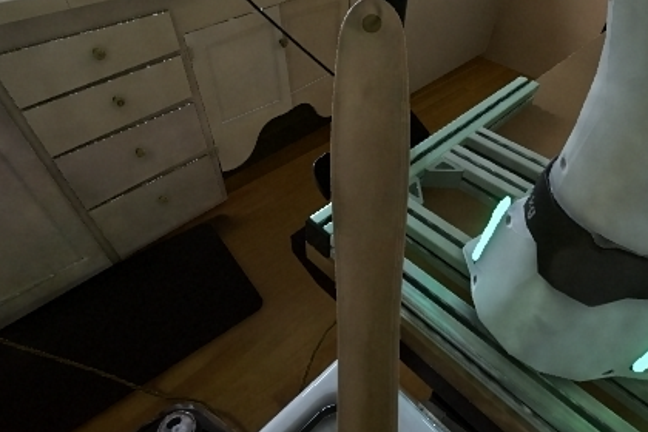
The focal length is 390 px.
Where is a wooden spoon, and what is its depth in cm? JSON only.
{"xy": [372, 406], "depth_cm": 11.6}
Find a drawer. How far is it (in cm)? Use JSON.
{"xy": [48, 64], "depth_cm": 98.2}
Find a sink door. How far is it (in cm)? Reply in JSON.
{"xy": [250, 57], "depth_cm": 142.4}
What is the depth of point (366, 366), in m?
0.117
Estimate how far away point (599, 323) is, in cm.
27.3
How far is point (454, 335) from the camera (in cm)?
35.0
